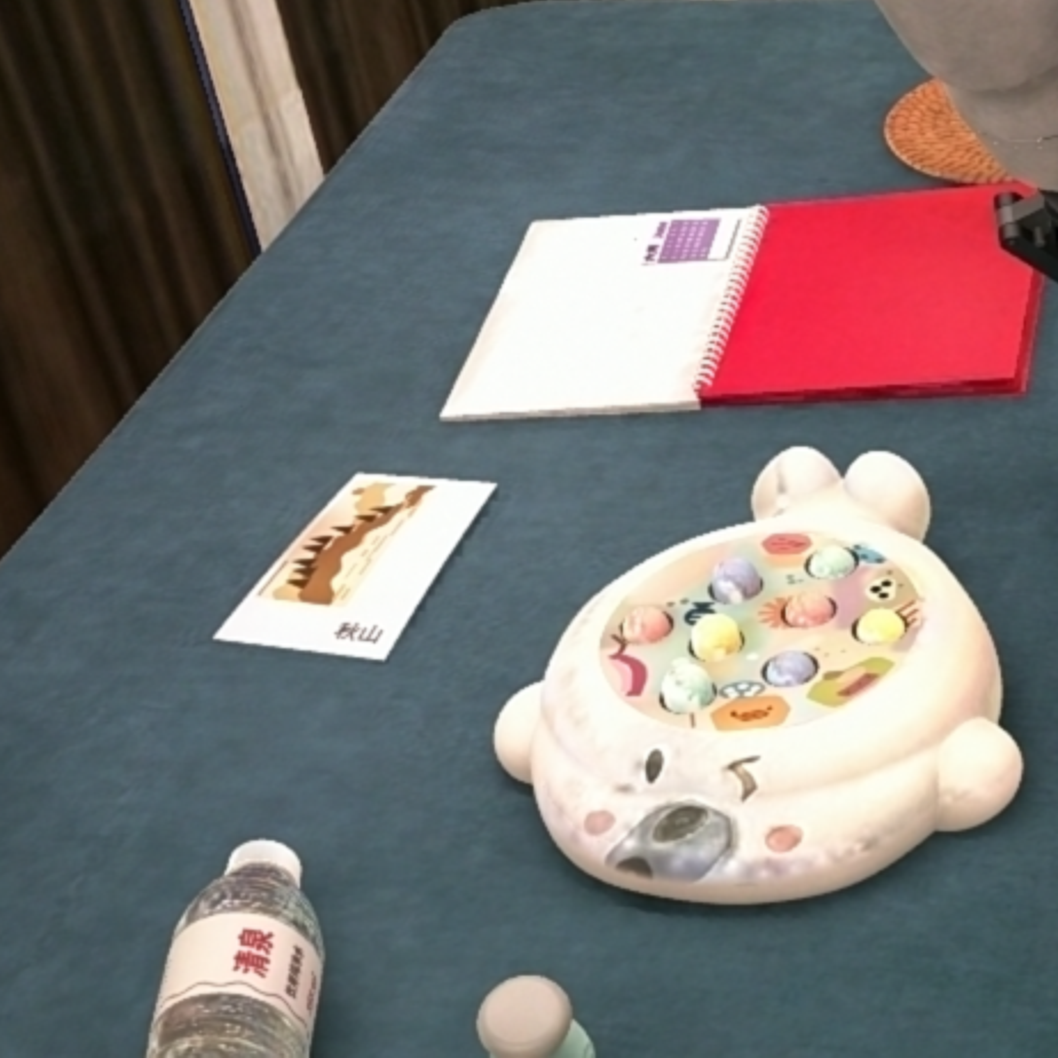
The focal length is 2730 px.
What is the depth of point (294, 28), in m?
2.027
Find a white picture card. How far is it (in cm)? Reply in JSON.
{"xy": [367, 587], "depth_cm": 133.9}
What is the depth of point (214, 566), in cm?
138.4
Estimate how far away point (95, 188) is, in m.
2.003
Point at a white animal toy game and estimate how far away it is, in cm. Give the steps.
Position in the image: (820, 720)
Edges: (536, 801), (968, 597)
Span in the image = sqrt((968 - 536)^2 + (801 - 597)^2) = 478 px
Real span ≈ 20.6 cm
Depth = focal length * real span / span in the image = 2730 * 20.6 / 478 = 117.7 cm
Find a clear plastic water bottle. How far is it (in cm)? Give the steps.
Position in the image: (218, 995)
Edges: (169, 954), (320, 979)
Span in the image = sqrt((320 - 169)^2 + (979 - 954)^2) = 153 px
Real span ≈ 5.9 cm
Depth = focal length * real span / span in the image = 2730 * 5.9 / 153 = 105.3 cm
